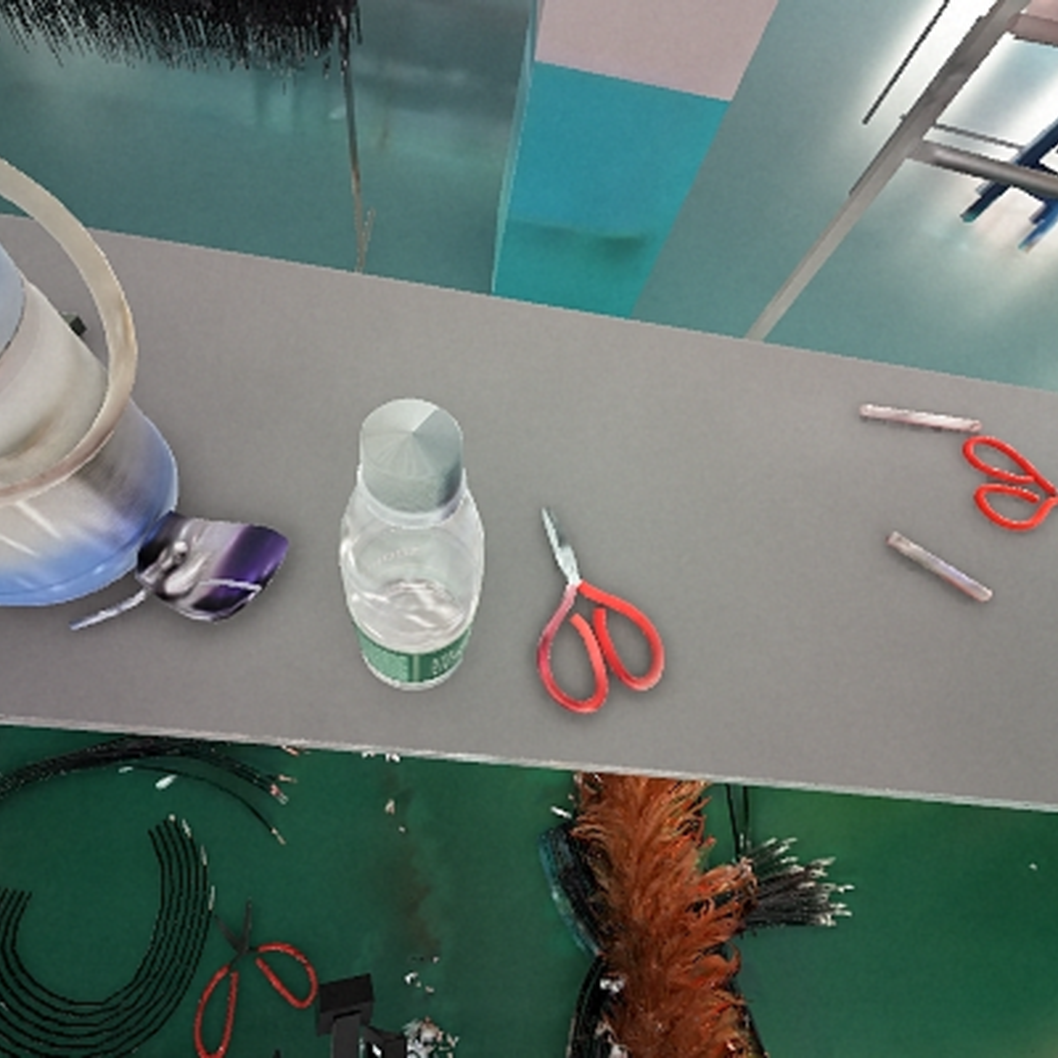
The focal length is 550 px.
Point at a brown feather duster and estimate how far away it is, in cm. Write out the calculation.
Location: (644, 808)
Edge pixels: (595, 917), (756, 909)
Size in the image = sqrt((756 - 595)^2 + (917 - 909)^2) = 161 px
Physical size: about 17.9 cm
Depth = focal length * physical size / size in the image = 550 * 17.9 / 161 = 61.1 cm
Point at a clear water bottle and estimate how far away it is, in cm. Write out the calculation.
Location: (427, 617)
Edge pixels: (343, 588), (480, 588)
Size in the image = 480 - 343 = 137 px
Physical size: about 5.3 cm
Depth = focal length * physical size / size in the image = 550 * 5.3 / 137 = 21.3 cm
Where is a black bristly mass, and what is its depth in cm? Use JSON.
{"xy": [289, 19], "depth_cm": 134.8}
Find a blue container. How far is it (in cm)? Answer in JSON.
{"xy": [75, 485], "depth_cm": 25.3}
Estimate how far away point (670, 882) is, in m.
0.621
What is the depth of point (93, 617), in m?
0.300
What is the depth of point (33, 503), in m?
0.240
